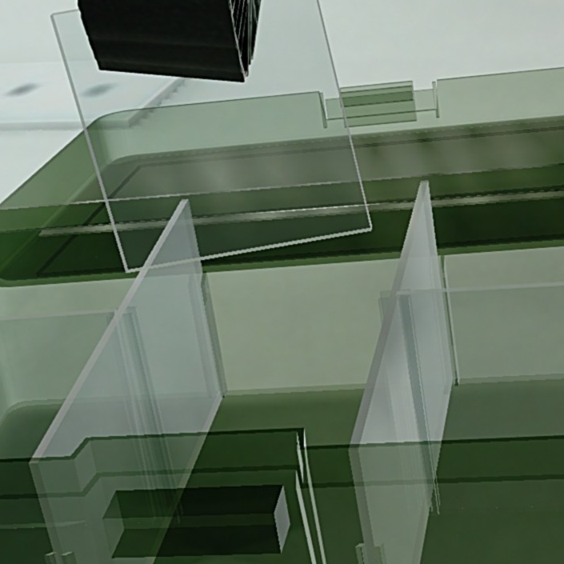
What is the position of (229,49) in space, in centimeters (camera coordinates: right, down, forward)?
(-0.9, -3.9, 29.2)

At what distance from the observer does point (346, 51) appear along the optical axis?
63.4cm

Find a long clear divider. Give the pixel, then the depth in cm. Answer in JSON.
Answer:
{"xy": [382, 410], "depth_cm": 29.7}

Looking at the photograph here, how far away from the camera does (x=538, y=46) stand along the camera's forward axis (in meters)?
0.60

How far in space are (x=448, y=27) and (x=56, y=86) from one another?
0.14m

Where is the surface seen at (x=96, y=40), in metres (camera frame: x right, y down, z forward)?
(-0.032, -0.041, 0.296)

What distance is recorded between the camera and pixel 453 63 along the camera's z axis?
602 millimetres

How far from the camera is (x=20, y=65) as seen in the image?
2.210 feet

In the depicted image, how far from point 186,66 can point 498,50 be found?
325 mm

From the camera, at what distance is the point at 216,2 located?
28.1 cm

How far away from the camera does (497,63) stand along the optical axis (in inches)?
23.41

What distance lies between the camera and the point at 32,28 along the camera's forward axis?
0.73 m

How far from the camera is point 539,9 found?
2.114 ft

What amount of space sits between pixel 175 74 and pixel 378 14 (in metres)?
0.38
